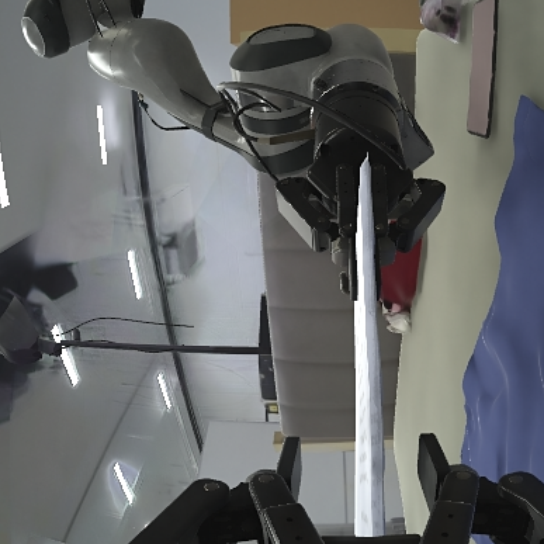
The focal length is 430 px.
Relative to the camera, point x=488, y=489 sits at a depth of 0.121 metres.
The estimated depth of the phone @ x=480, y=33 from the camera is 0.394 metres.
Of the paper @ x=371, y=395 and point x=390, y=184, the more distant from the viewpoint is point x=390, y=184.
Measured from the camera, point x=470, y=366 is 0.484 metres away.
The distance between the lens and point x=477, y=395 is 0.454 metres.
